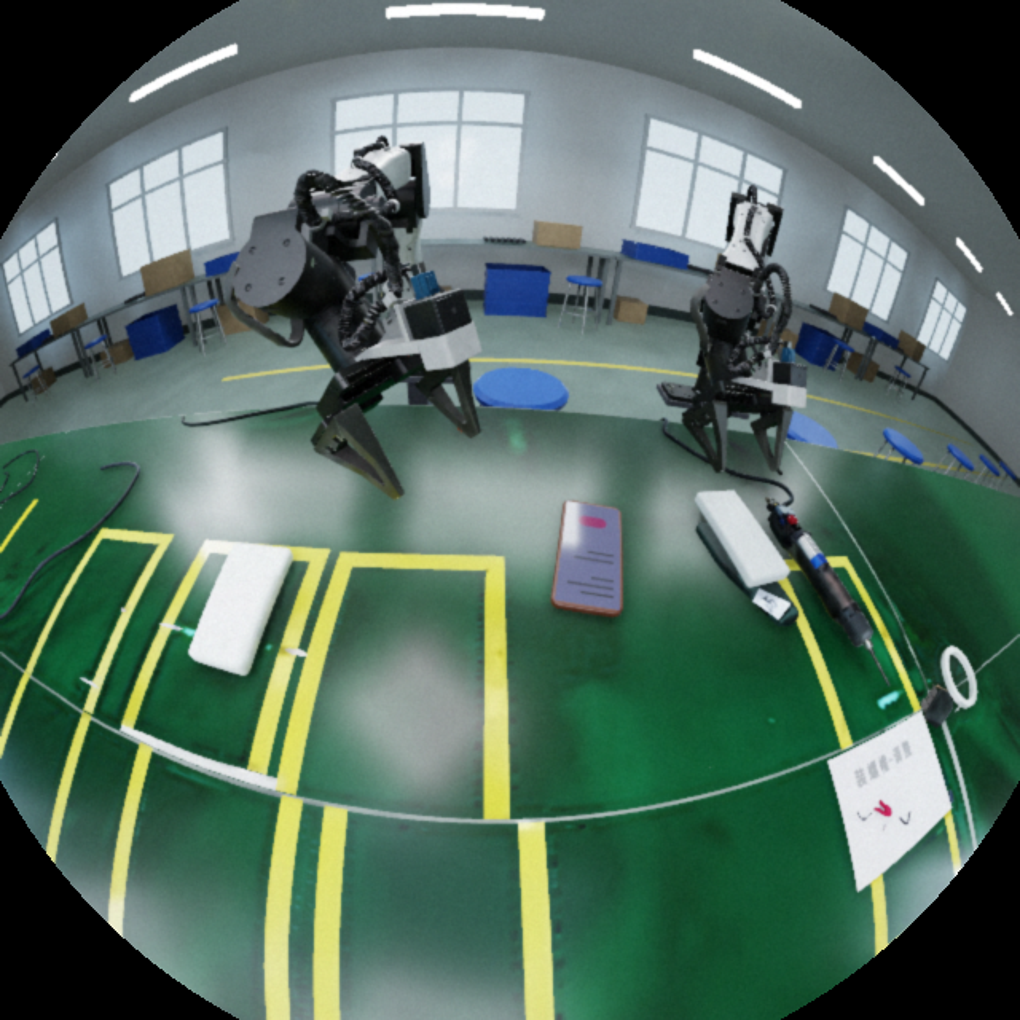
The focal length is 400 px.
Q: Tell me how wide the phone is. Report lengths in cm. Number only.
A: 7.4
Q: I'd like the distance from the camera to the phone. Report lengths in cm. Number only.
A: 43.1
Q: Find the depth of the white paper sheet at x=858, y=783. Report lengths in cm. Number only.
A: 22.1
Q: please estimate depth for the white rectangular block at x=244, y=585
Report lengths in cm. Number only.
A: 34.5
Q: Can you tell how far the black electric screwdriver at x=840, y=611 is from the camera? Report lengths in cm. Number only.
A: 34.3
